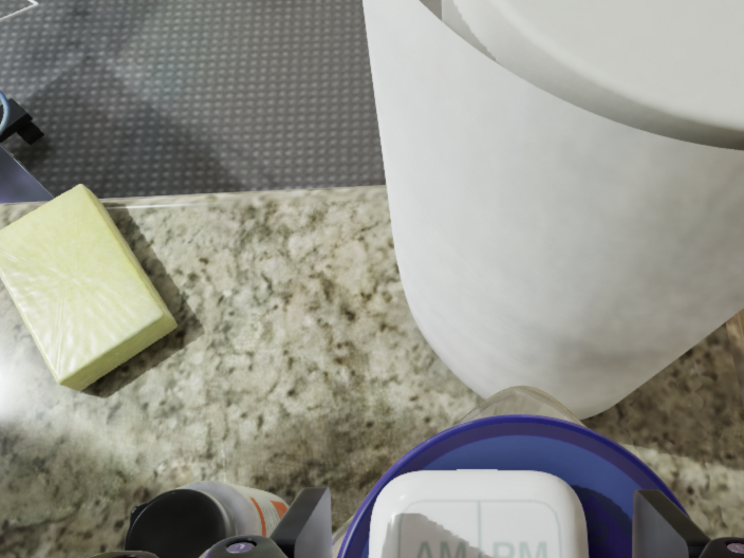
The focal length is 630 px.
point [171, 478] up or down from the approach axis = down
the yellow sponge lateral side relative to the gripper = left
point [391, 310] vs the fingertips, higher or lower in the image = higher
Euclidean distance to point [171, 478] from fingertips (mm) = 263
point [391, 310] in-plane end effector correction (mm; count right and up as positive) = [-44, 49]
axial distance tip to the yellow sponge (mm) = 218
